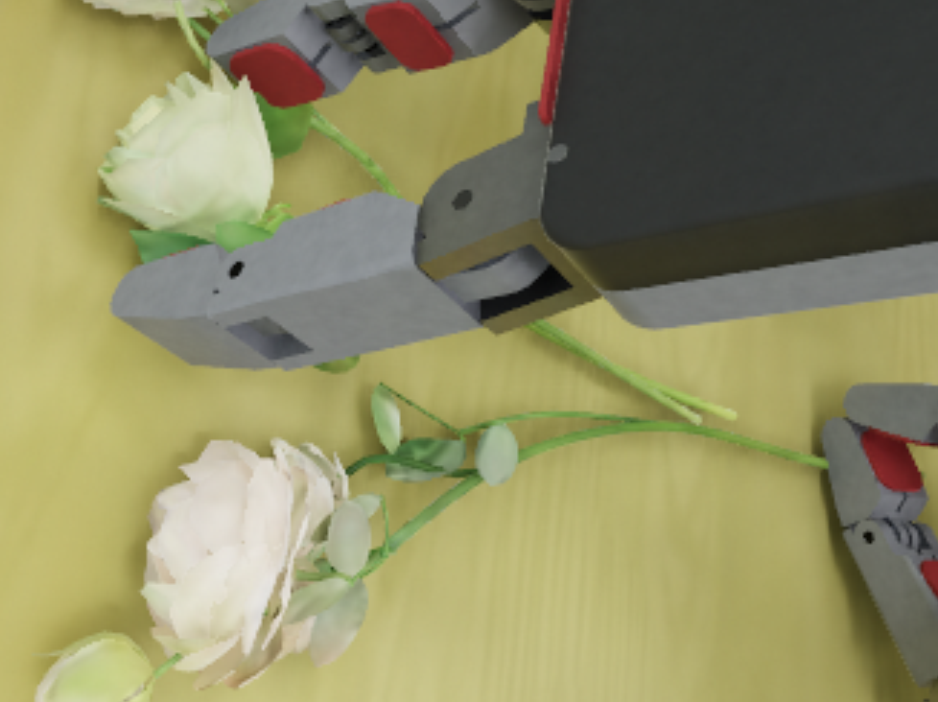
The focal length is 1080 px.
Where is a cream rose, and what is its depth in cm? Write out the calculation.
Pixel: (220, 185)
Endpoints: (109, 192), (267, 140)
Apparent size = sqrt((267 - 109)**2 + (192 - 140)**2) = 166 px
Real size ~ 6.1 cm
Depth = focal length * real size / apparent size = 1080 * 6.1 / 166 = 39.7 cm
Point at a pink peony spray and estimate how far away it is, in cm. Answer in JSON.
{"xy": [243, 608], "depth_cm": 30.0}
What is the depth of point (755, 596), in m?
0.494
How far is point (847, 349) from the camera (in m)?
0.582
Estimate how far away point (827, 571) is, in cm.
52.1
